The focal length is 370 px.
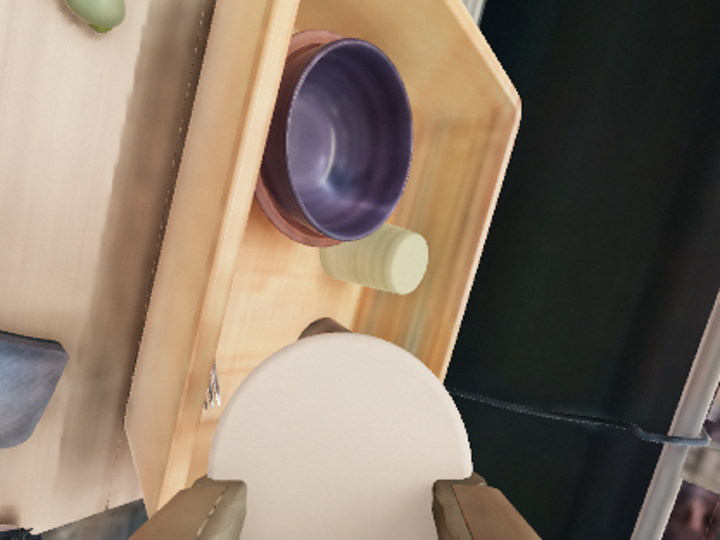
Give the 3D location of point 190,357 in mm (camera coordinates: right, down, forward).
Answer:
(-83, 44, 181)

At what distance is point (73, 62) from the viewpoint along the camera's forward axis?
0.226 metres

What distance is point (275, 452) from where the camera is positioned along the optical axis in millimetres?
79

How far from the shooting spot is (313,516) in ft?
0.245

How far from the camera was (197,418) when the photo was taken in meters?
0.189

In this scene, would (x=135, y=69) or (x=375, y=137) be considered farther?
(x=375, y=137)

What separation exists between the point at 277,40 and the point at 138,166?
149 mm

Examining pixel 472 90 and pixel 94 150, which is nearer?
pixel 94 150

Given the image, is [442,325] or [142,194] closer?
[142,194]

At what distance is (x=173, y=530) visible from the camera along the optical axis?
2.58 inches

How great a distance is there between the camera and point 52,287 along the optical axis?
0.242 m

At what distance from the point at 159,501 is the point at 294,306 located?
0.225 m

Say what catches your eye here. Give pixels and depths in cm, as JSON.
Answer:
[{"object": "dark bowl", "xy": [365, 159], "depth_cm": 35.9}, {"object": "white round container", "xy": [378, 414], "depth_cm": 8.1}]

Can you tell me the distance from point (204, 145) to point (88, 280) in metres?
0.122

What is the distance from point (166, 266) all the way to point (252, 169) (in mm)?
127

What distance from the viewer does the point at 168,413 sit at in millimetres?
221

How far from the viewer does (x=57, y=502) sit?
27.2 cm

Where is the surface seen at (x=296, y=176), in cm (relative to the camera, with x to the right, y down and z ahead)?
(-5.7, -8.2, 33.5)
